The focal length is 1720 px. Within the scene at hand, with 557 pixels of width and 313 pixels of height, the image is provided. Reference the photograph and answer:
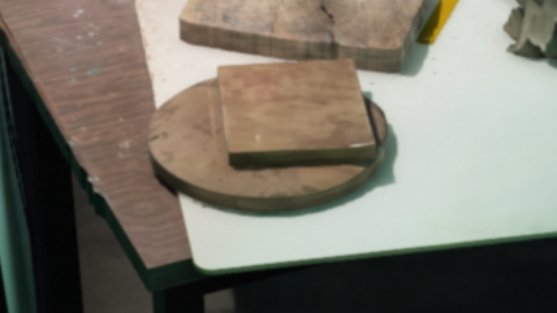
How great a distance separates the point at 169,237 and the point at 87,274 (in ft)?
3.671

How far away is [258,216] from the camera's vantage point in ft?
5.910

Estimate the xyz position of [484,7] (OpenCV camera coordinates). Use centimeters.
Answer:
(26.1, -19.0, 218.6)

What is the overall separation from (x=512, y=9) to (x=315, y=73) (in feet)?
0.987

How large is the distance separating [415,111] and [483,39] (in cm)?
19.1

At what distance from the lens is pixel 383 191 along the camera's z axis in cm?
183.8

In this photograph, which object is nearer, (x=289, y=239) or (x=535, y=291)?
(x=289, y=239)

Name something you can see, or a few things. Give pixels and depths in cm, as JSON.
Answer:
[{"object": "round wooden board", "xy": [197, 147], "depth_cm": 187.2}, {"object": "rectangular wooden block", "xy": [299, 114], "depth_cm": 189.2}]

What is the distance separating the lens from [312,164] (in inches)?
72.52

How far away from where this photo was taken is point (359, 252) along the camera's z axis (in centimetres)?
174.6

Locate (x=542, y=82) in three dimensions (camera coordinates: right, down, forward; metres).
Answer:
(0.309, -0.087, 2.028)

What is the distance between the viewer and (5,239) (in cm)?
186.1

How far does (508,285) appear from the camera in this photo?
9.337 ft

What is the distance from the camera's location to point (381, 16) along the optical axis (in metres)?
2.096

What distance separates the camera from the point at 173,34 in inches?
83.99

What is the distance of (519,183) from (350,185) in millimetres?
183

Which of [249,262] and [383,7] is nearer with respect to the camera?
[249,262]

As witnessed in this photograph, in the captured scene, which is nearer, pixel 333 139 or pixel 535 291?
pixel 333 139
